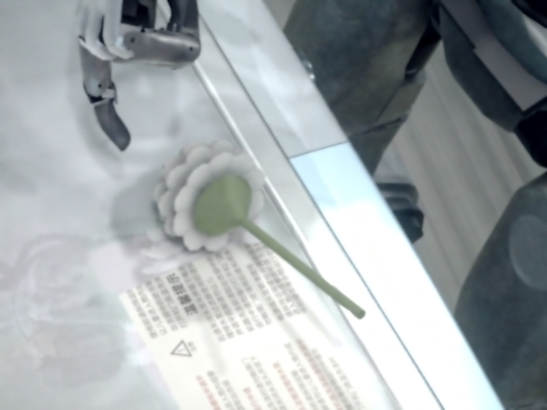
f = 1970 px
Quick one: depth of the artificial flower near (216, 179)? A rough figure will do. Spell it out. Ninety-six centimetres.
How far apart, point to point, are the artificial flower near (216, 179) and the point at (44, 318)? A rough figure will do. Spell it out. Eleven centimetres.
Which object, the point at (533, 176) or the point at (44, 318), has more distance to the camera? The point at (533, 176).
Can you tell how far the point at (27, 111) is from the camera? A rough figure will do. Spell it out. One hundred two centimetres.
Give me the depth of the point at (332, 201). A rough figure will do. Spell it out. One hundred two centimetres.
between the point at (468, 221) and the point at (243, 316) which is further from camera The point at (468, 221).
